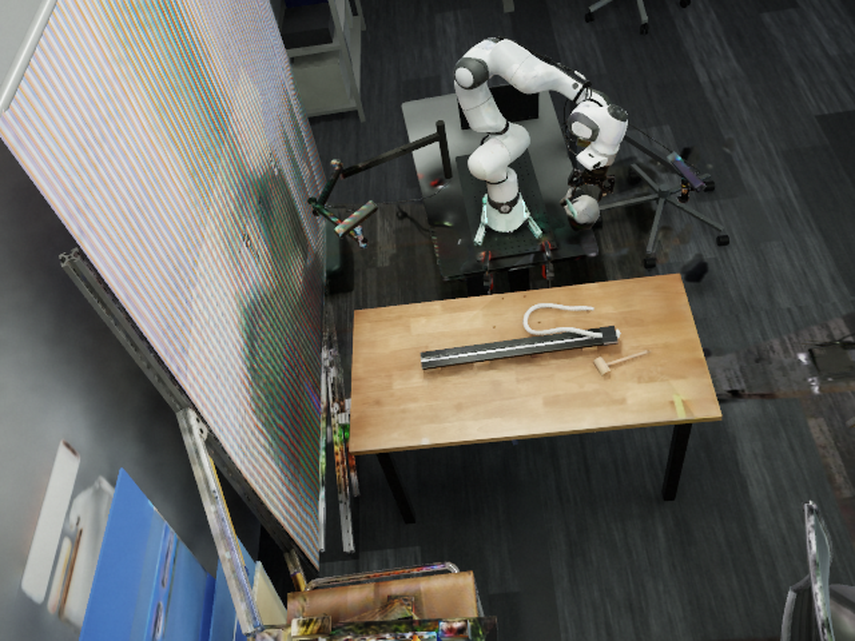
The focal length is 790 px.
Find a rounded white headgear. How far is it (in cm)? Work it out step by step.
Pixel: (585, 214)
Endpoints: (566, 215), (596, 200)
Size in pixels = sqrt((596 - 566)**2 + (215 - 200)**2) = 34 px
True size ~ 11.9 cm
Depth = focal length * true size / size in pixels = 790 * 11.9 / 34 = 276.5 cm
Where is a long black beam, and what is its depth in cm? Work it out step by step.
Pixel: (510, 347)
Endpoints: (421, 363), (619, 335)
Size in pixels = sqrt((619 - 421)**2 + (363 - 335)**2) = 200 px
True size ~ 68.0 cm
Depth = focal length * true size / size in pixels = 790 * 68.0 / 200 = 268.6 cm
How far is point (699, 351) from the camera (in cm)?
264.5
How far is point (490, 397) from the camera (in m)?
2.658
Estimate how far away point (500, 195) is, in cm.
287.1
